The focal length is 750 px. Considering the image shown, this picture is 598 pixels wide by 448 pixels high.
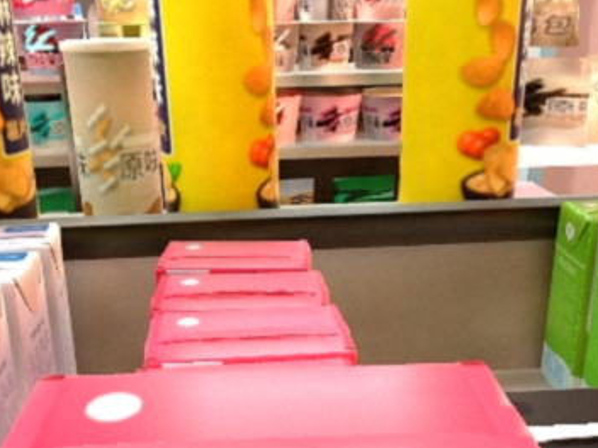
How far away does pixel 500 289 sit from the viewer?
1.406ft

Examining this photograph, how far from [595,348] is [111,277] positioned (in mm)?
252

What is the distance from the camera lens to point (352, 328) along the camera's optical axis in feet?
1.40

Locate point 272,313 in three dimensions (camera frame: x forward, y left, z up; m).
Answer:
(0.252, 0.009, -0.030)

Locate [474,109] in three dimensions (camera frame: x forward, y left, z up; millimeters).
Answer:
(431, -98, 63)

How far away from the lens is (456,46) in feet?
1.39

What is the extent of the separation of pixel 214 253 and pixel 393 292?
13.8 cm

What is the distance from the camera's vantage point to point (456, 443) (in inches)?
3.34

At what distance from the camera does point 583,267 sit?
1.250 feet

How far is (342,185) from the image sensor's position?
5.536 feet

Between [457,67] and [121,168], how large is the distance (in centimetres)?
25.1

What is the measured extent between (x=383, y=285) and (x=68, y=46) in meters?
0.28

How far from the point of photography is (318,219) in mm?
405

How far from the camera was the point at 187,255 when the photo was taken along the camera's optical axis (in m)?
0.32

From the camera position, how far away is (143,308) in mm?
410

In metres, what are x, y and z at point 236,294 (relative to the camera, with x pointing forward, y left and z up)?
(0.273, 0.023, -0.026)
